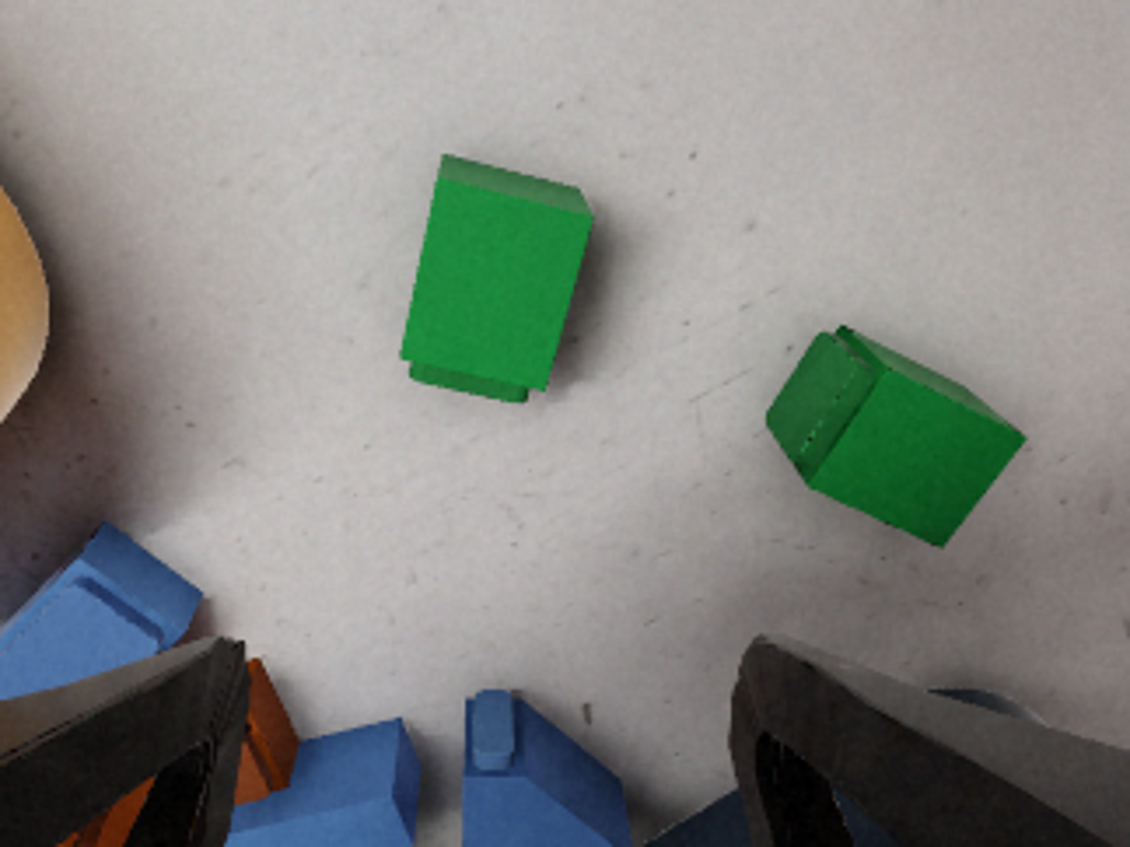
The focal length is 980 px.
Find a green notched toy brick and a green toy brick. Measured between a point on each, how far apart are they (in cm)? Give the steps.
Green notched toy brick: pixel (460, 341), depth ≈ 20.3 cm
Green toy brick: pixel (865, 453), depth ≈ 21.8 cm
Gap across the image ≈ 9.2 cm
Depth gap = 21.8 − 20.3 = 1.5 cm
Total distance = √(gap across the image² + depth gap²) = √(9.2² + 1.5²) = 9.3 cm
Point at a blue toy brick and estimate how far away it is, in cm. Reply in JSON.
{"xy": [537, 789], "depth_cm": 25.6}
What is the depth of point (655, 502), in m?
0.257
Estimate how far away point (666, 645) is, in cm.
27.7
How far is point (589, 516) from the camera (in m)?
0.258
